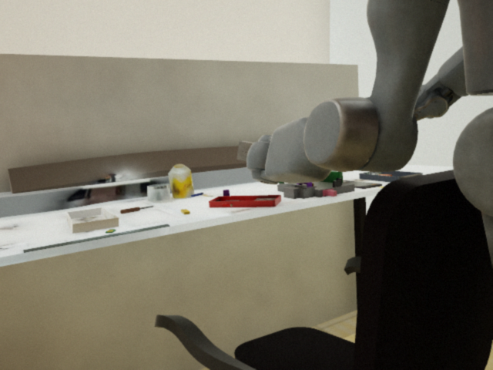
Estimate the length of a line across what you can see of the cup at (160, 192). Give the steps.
Real size: about 6.6 cm
Edge pixels: (147, 192), (170, 192)
Apparent size = 170 - 147 = 23 px
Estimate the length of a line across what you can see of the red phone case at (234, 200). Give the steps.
Real size: about 18.2 cm
Edge pixels: (208, 201), (281, 200)
Apparent size = sqrt((281 - 208)^2 + (201 - 200)^2) = 73 px
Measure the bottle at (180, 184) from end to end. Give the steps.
Real size: about 9.2 cm
Edge pixels: (178, 168), (183, 197)
Apparent size = sqrt((183 - 178)^2 + (197 - 168)^2) = 29 px
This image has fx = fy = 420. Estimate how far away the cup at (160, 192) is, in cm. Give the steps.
Distance from the camera = focal length * real size / apparent size = 420 * 6.6 / 23 = 120.5 cm
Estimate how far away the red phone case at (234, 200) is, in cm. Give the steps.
Distance from the camera = focal length * real size / apparent size = 420 * 18.2 / 73 = 104.7 cm
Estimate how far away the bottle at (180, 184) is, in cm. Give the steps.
Distance from the camera = focal length * real size / apparent size = 420 * 9.2 / 29 = 133.2 cm
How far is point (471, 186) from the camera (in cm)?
53.8
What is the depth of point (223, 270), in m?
1.654
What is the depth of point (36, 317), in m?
1.316
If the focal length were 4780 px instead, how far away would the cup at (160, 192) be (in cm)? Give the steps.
Distance from the camera = focal length * real size / apparent size = 4780 * 6.6 / 23 = 1371.7 cm
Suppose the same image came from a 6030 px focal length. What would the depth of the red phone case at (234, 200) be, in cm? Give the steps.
Distance from the camera = focal length * real size / apparent size = 6030 * 18.2 / 73 = 1503.4 cm
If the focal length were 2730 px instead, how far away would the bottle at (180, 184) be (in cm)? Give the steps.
Distance from the camera = focal length * real size / apparent size = 2730 * 9.2 / 29 = 866.1 cm
